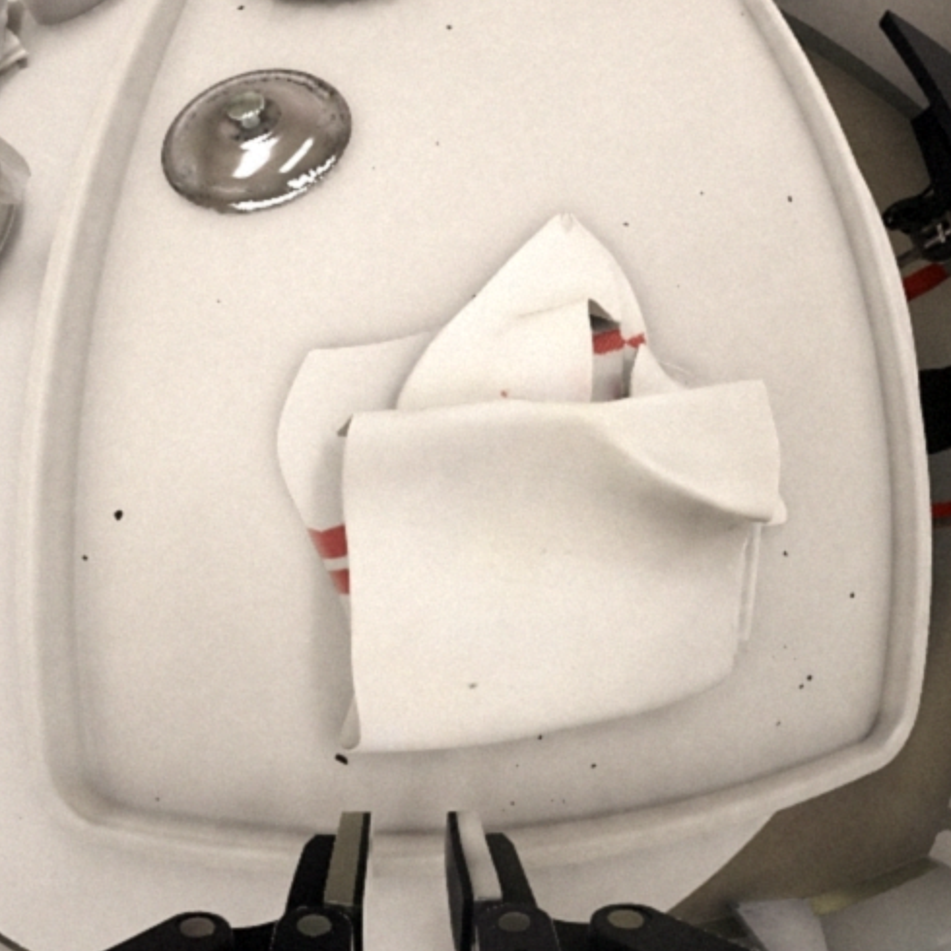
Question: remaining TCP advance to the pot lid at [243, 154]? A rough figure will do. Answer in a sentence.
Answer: In the pointing direction, the distance still to close between the jaws and the pot lid at [243, 154] is 8 centimetres.

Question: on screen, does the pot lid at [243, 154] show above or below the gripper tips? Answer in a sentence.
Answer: The pot lid at [243, 154] appears above the gripper tips in the photo.

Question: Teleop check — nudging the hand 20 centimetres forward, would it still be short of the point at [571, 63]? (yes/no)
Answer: No.

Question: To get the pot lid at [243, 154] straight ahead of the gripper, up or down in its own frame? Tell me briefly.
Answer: Move the gripper up.

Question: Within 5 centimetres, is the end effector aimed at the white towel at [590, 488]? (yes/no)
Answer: No.

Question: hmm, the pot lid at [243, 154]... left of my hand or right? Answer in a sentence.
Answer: In the photo, the pot lid at [243, 154] is found to the left of the gripper.

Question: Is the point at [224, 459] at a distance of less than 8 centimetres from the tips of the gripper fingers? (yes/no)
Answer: No.

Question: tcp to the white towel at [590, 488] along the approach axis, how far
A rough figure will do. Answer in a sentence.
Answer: Counting only the direction the gripper points, the white towel at [590, 488] is ahead of the jaw tips by 3 centimetres.

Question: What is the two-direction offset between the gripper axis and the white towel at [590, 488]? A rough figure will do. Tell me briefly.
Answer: You'd move 5 centimetres right and 9 centimetres up.

